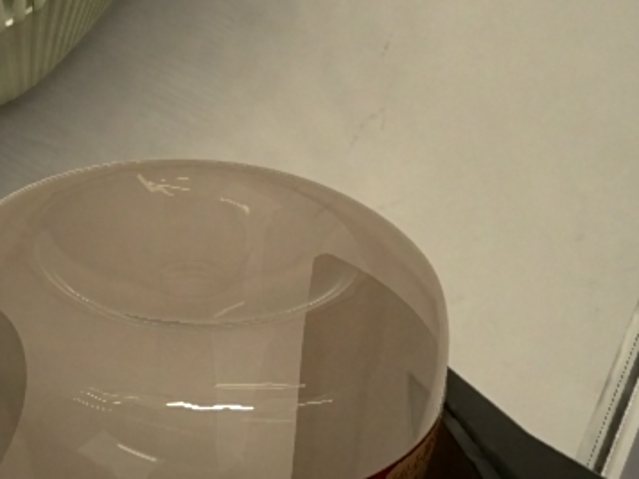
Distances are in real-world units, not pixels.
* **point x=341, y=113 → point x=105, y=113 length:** 112 mm
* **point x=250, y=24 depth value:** 470 mm
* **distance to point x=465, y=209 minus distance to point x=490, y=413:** 378 mm
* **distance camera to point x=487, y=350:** 496 mm
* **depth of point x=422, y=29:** 492 mm
